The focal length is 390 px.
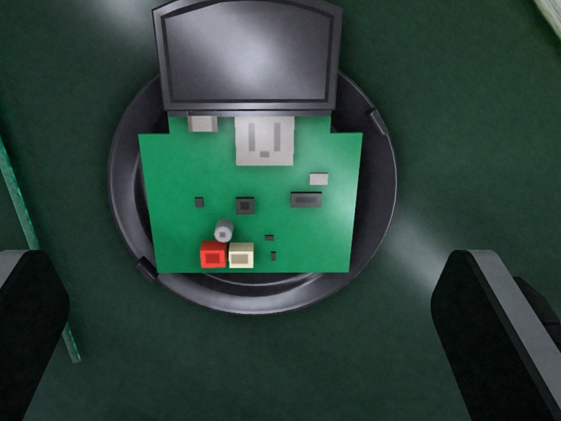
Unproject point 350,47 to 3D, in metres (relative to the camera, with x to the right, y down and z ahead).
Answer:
(0.020, -0.045, 0.111)

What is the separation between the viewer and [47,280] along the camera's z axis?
8.0 centimetres

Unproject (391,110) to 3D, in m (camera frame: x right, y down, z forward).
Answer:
(0.033, -0.030, 0.118)

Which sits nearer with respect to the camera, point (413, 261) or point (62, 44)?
point (62, 44)

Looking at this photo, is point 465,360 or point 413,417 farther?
point 413,417

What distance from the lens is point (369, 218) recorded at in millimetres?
126

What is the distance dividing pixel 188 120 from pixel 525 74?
0.317 feet

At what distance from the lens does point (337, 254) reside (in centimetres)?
12.0

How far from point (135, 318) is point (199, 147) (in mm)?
78

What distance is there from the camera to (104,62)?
109 mm

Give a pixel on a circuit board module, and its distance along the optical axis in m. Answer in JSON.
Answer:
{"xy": [239, 227], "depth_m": 0.115}

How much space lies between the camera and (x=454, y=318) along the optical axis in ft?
0.267

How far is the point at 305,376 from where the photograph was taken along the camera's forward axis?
16.0 centimetres

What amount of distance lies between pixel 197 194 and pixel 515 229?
10.7 cm

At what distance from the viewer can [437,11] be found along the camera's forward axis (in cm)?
10.8

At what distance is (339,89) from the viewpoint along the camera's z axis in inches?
4.29

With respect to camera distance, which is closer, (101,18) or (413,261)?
(101,18)

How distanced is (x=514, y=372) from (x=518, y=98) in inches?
3.45
